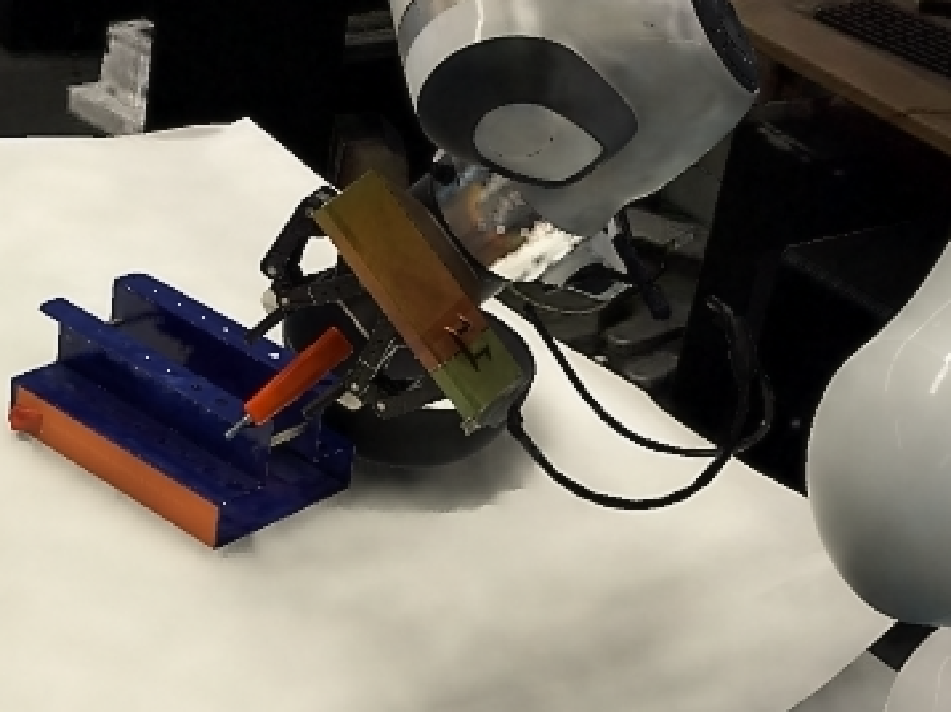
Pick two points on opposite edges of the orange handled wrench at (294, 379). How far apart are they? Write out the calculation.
True size ≈ 9.2 cm
Edges: (226, 438), (344, 337)
Apparent size = sqrt((344 - 226)^2 + (438 - 337)^2) = 155 px
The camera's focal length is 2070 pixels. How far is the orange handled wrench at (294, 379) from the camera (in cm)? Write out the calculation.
Distance = focal length * true size / apparent size = 2070 * 9.2 / 155 = 122.9 cm
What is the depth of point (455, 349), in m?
1.070
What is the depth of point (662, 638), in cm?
123.1
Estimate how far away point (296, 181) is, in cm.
173.5
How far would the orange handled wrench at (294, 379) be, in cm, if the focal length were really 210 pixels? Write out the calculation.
Distance = focal length * true size / apparent size = 210 * 9.2 / 155 = 12.5 cm
